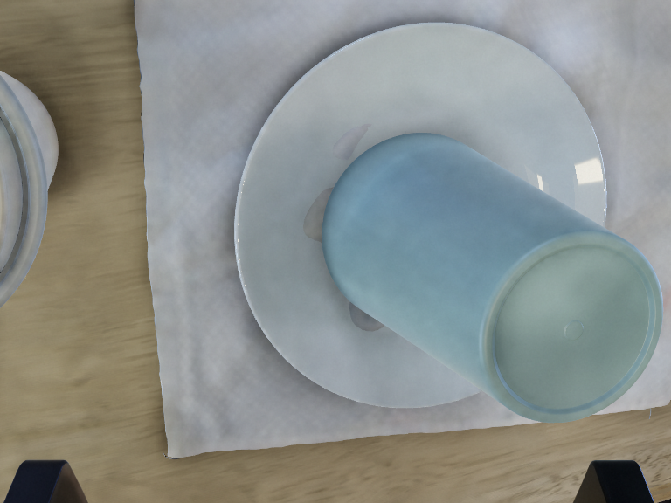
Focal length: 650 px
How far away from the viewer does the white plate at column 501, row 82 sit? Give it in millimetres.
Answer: 281 millimetres
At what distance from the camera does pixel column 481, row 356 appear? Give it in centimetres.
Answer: 17.3 centimetres
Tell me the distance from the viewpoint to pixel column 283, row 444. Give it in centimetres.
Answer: 31.4 centimetres
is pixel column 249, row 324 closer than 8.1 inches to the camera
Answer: No
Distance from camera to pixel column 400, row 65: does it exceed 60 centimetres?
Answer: No
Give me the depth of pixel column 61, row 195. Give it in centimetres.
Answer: 26.5 centimetres
